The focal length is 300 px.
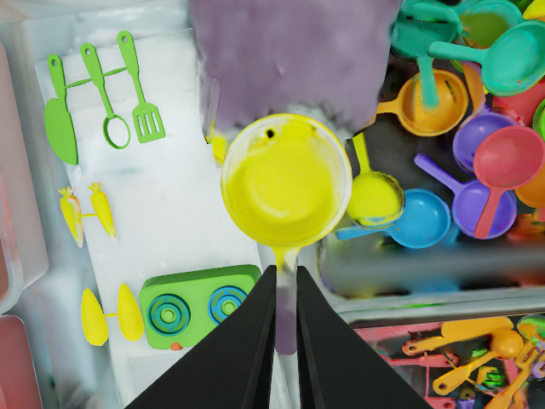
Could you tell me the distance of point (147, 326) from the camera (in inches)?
8.36

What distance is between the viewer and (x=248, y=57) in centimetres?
17.3

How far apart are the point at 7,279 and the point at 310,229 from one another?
20.9cm

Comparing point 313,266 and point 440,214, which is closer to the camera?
point 313,266

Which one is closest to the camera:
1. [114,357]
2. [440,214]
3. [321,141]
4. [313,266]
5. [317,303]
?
[317,303]

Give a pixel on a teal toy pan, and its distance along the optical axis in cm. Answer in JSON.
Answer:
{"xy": [519, 53], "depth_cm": 18.5}

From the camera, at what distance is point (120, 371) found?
0.23 m

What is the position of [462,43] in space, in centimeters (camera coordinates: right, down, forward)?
(12.8, -10.8, 19.9)

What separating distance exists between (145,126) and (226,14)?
9.3cm

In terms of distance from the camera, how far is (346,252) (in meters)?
0.22

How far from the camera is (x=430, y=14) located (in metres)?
0.19

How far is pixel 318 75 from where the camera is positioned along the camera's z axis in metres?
0.17

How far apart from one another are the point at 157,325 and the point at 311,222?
0.16 meters

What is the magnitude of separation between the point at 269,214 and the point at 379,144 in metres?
0.13

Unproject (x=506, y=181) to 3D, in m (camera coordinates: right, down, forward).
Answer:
(0.155, -0.016, 0.196)

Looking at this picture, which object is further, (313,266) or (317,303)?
(313,266)

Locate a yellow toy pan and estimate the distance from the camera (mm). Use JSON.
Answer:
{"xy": [285, 160], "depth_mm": 115}

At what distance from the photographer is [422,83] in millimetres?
177

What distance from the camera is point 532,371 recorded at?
0.669ft
